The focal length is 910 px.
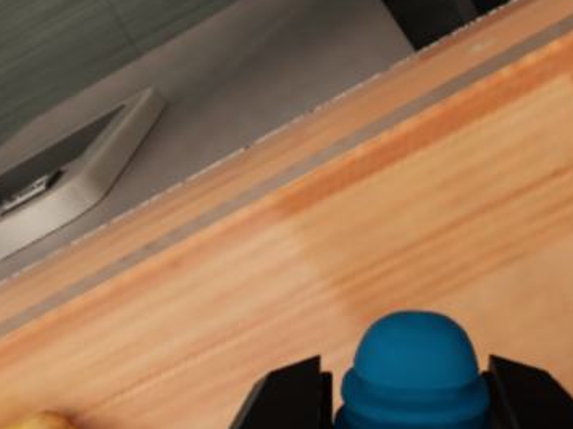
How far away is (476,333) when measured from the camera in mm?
196

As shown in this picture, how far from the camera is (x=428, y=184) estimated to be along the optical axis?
18.5cm

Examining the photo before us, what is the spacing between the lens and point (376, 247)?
0.190m

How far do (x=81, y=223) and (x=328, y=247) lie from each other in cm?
12.7

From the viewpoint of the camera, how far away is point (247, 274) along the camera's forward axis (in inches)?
7.58

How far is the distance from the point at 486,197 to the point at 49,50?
0.812 meters

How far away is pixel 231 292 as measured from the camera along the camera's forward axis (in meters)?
0.194

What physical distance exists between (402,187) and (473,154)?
16mm

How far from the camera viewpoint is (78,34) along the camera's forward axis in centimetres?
92.6

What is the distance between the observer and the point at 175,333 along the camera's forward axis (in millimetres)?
197

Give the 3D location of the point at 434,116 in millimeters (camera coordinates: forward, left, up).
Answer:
(181, -29, 19)

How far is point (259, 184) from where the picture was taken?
18.1 cm

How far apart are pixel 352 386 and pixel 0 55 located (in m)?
0.888

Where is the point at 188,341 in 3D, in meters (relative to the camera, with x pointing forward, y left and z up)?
(0.198, 0.021, -0.027)

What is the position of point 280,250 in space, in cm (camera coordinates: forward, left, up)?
(19.1, 0.1, -0.8)

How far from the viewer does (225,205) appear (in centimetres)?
18.3

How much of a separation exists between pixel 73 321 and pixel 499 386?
10.8cm
